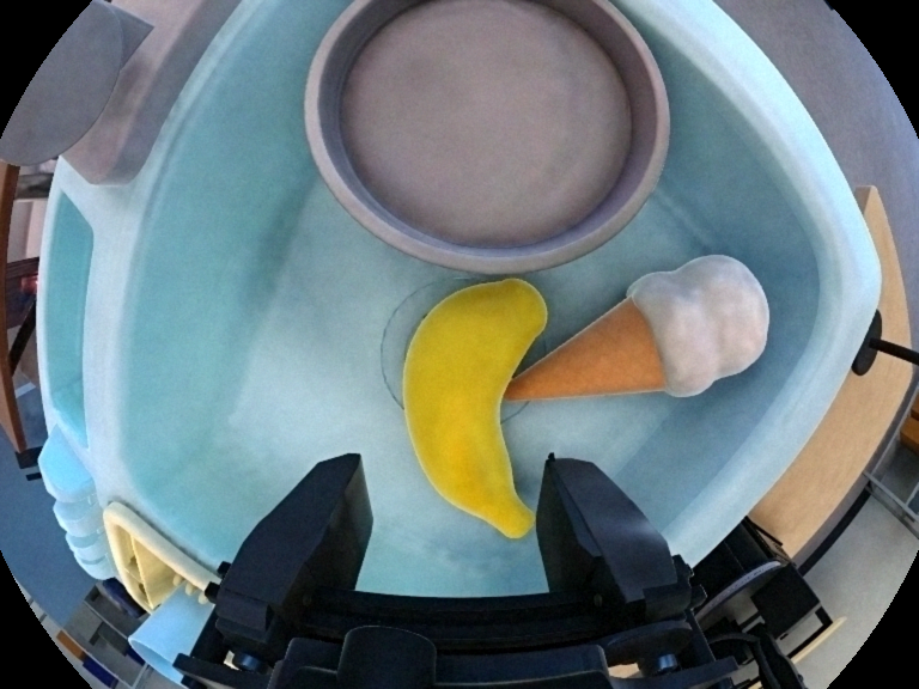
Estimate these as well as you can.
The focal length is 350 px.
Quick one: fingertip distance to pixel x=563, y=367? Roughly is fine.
About 5 cm.
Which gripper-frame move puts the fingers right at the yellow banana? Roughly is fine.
0 cm to the right, 2 cm up, 1 cm forward.
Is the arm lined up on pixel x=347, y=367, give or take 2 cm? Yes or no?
No.
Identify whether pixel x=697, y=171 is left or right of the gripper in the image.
Right.
